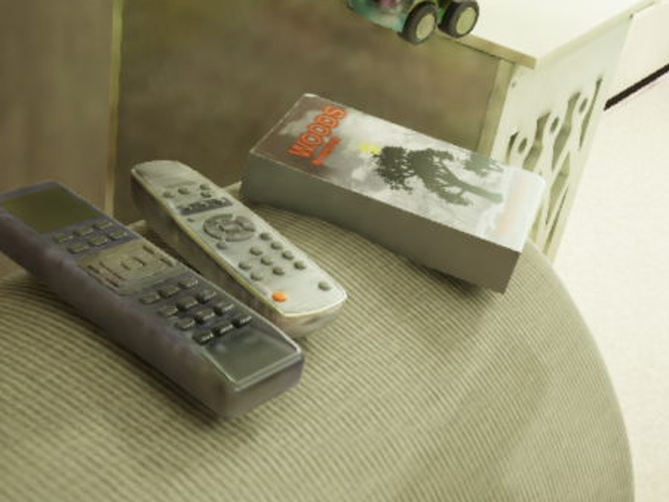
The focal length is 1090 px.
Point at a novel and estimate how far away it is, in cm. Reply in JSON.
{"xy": [364, 178], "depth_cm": 66.1}
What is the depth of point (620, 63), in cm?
246.6
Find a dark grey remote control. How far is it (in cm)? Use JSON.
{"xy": [241, 363], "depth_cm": 49.3}
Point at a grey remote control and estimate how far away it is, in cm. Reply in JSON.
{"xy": [220, 233], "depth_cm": 58.8}
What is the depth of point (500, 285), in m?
0.64
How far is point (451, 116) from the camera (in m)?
0.83
